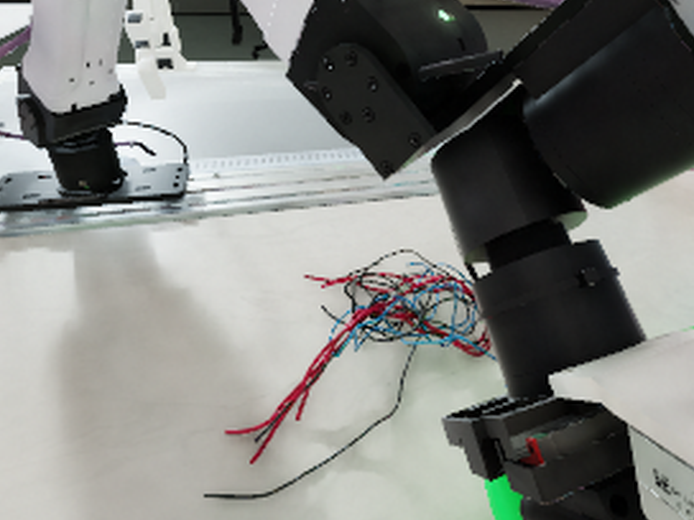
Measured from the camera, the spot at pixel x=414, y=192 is 59 cm away.
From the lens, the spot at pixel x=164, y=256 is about 50 cm away.
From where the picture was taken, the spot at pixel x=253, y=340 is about 41 cm away.
